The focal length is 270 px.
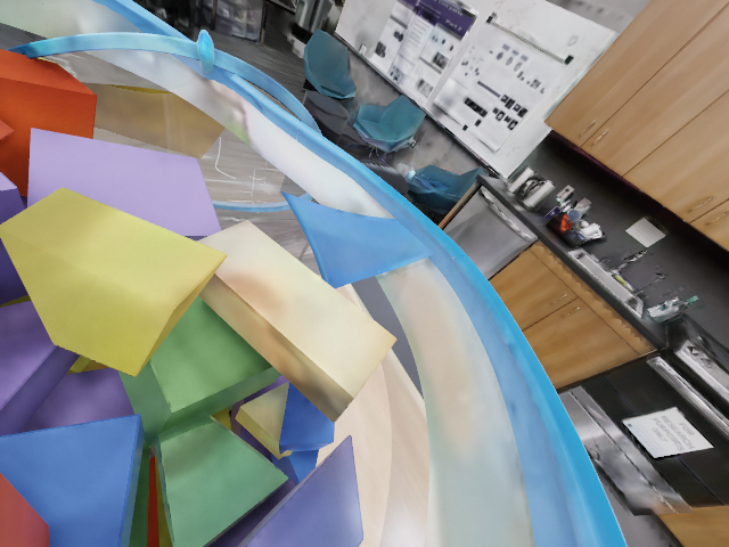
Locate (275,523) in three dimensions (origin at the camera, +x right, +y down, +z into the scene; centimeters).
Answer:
(-2.8, 7.9, 8.4)

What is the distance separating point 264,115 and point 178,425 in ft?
0.61

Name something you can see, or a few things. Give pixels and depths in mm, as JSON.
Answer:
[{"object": "pale block", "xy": [291, 298], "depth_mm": 120}, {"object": "green block", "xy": [221, 490], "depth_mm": 120}, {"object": "yellow block", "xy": [133, 282], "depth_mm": 86}]

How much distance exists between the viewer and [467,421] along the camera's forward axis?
0.09 meters

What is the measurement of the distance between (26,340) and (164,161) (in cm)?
11.5

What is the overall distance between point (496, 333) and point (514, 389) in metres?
0.02

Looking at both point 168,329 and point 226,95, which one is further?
point 226,95

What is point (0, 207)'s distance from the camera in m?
0.10

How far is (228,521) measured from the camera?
120 mm

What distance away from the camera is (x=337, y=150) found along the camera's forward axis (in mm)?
169

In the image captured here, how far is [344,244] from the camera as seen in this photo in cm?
17.8

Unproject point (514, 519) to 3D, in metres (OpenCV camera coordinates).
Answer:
(0.032, 0.053, 0.058)

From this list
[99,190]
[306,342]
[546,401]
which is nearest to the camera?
[546,401]

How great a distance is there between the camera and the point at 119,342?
0.264 feet

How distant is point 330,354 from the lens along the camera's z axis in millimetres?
108

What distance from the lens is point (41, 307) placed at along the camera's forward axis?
8.1 centimetres

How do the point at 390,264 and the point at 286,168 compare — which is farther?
the point at 286,168

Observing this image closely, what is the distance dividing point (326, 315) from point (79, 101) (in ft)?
0.63
